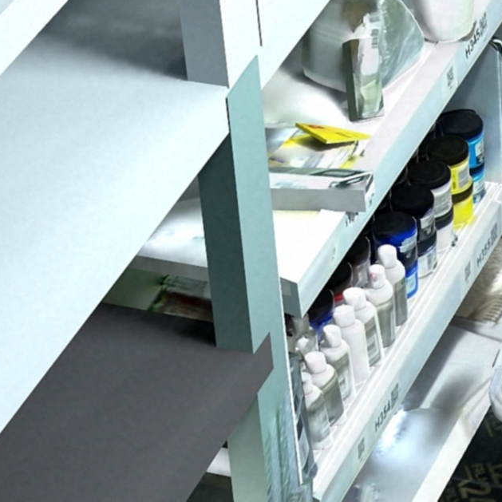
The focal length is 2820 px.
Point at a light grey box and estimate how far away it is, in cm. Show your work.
Location: (299, 180)
Opposite edges: (321, 167), (321, 209)
Apparent span = 209 − 167 = 42 px
True span ≈ 4.9 cm
Depth = focal length × true span / apparent span = 2820 × 4.9 / 42 = 329.0 cm
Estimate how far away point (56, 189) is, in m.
2.597
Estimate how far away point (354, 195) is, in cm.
308.5
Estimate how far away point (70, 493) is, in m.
2.737
